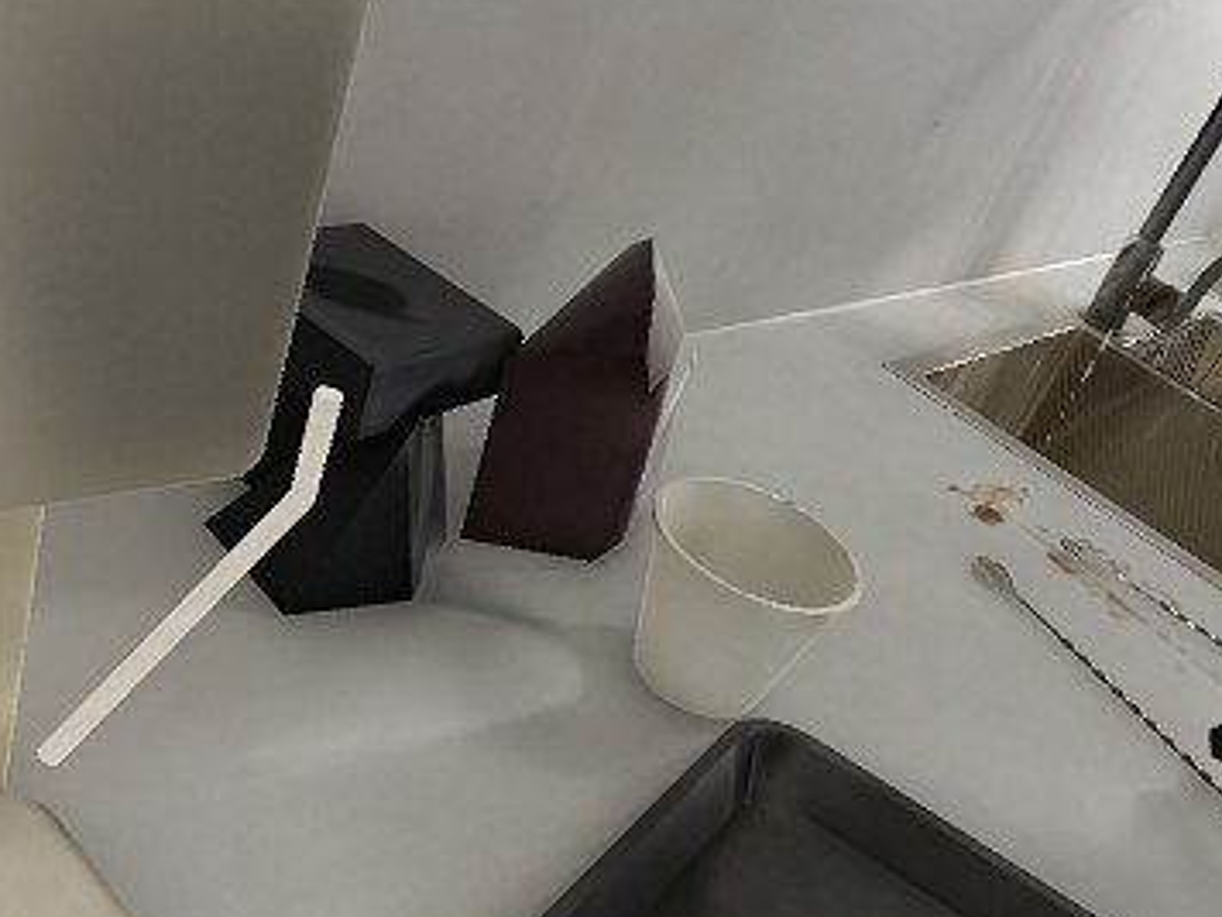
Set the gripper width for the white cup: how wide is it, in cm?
roughly 10.2 centimeters
